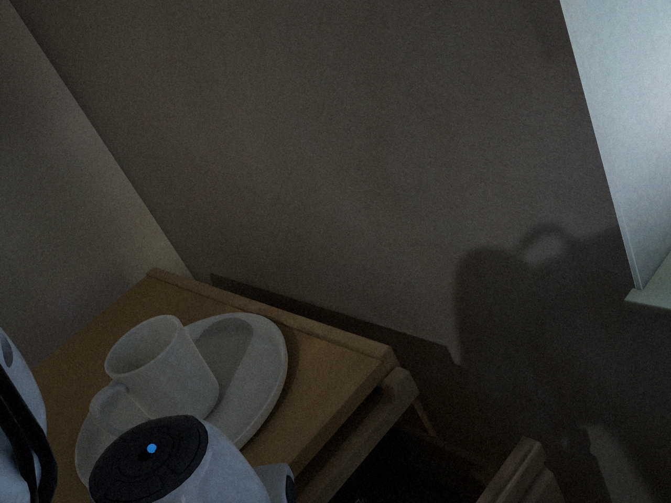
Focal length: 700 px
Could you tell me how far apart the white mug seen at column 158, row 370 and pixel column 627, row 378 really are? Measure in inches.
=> Around 17.9 inches
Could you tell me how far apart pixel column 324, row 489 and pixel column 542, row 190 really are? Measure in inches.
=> Around 13.4 inches
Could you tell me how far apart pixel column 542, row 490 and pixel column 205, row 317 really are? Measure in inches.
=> Around 19.2 inches
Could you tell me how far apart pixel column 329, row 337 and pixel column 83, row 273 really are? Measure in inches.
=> Around 25.4 inches
